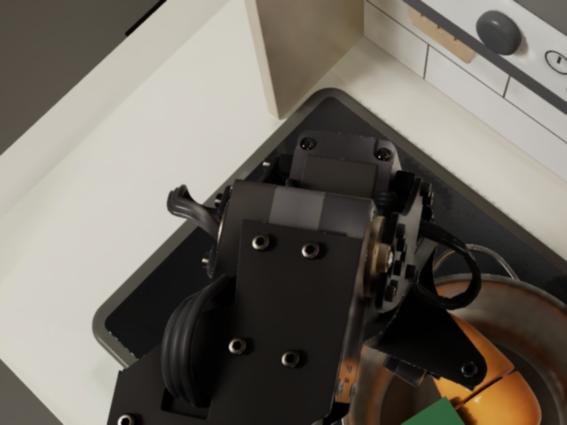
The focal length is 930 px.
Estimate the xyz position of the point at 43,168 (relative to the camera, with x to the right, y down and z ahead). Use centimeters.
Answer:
(-13.6, -2.5, 52.8)

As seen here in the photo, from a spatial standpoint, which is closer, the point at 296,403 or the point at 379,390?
the point at 296,403

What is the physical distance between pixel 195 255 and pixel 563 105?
294 mm

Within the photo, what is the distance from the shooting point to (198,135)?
20.74 inches

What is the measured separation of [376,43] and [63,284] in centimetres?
22.2

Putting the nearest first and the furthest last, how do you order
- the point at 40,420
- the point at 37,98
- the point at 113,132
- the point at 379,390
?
the point at 379,390 → the point at 113,132 → the point at 40,420 → the point at 37,98

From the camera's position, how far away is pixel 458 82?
501 millimetres

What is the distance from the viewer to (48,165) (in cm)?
52.8

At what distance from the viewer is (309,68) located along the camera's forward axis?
1.676 feet

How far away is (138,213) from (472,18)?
312 mm

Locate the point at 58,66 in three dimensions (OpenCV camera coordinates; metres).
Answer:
(-0.289, -0.189, 1.203)

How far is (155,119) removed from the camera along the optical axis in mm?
533

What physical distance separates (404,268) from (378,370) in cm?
21.7

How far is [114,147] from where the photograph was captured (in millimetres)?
529

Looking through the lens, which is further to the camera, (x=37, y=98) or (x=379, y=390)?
(x=37, y=98)

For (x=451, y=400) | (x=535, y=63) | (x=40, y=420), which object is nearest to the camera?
(x=535, y=63)

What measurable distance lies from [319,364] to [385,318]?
0.081 m

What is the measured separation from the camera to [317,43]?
49.8 cm

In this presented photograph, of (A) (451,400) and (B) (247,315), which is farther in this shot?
(A) (451,400)

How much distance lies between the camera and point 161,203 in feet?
1.685

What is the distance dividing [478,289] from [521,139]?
0.220 meters

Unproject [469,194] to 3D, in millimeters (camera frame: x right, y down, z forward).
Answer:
(99, -10, 495)

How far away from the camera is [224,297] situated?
0.705 feet
